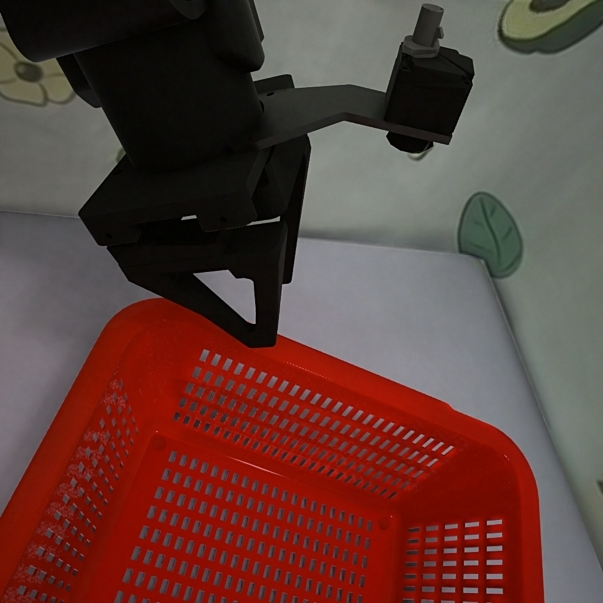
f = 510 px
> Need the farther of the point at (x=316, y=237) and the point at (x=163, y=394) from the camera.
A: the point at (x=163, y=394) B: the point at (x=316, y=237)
B
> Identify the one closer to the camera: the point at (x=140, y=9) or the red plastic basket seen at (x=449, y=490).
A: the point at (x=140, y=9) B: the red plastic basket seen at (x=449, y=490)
A
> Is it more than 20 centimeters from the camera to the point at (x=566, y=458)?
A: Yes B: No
A
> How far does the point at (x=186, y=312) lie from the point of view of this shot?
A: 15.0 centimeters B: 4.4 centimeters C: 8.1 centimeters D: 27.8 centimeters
D
